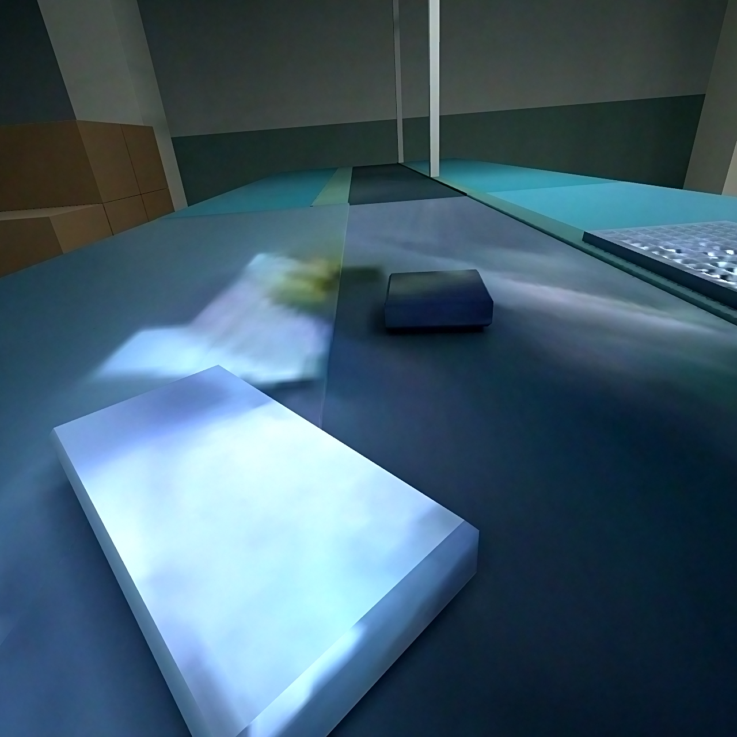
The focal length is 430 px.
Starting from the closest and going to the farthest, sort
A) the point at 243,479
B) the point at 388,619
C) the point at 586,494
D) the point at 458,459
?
the point at 388,619, the point at 243,479, the point at 586,494, the point at 458,459

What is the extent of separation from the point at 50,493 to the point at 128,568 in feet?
0.39

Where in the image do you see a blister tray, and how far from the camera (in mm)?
[690,253], 464 mm

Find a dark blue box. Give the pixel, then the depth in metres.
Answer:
[430,292], 0.371 metres

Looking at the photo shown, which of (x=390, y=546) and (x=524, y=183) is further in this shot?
(x=524, y=183)

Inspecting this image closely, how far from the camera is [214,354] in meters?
0.35

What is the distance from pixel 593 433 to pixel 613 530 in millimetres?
69

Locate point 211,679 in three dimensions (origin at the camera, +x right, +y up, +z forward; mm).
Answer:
(-38, -76, 106)

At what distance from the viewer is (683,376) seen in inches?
11.12

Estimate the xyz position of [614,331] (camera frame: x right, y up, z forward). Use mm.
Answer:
(199, 30, 352)

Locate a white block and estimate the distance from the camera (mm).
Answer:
(350, 566), 131 mm

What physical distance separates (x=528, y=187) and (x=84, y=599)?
1.35 m

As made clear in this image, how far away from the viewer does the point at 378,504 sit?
0.15m

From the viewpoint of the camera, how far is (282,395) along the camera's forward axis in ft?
0.93

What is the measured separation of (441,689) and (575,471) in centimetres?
12.2

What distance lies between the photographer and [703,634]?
0.14m

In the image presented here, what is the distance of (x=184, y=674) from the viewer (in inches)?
4.21

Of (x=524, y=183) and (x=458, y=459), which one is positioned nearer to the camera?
(x=458, y=459)

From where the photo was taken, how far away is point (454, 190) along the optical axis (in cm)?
135.6

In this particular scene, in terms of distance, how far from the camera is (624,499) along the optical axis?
0.19 meters
